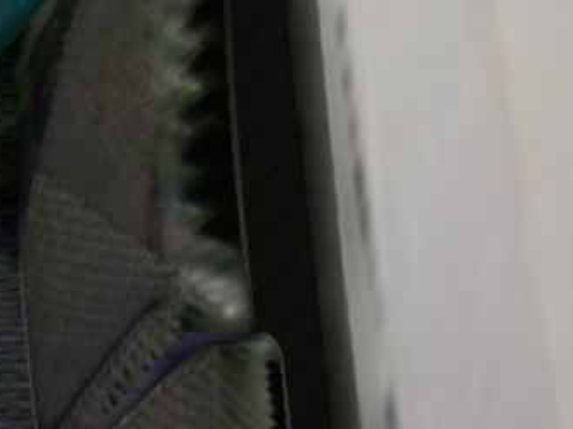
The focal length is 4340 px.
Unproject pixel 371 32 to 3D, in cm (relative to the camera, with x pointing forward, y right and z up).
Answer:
(433.9, 8.5, 18.3)

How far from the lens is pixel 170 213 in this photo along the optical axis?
13.930 feet

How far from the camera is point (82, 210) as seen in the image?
4404mm

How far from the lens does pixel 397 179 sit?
4.244m

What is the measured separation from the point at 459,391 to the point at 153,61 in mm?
522

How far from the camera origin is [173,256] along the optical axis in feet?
13.855

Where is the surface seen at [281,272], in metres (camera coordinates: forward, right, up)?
(4.428, -0.005, -0.059)

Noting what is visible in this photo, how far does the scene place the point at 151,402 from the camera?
4.276 meters

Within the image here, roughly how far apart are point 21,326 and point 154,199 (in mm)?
346

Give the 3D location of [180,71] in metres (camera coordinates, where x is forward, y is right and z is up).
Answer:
(4.324, -0.105, 0.142)

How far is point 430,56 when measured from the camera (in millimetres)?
4146

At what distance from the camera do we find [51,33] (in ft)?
14.923

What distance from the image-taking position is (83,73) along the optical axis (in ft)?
14.601

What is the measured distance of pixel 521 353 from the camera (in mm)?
3865
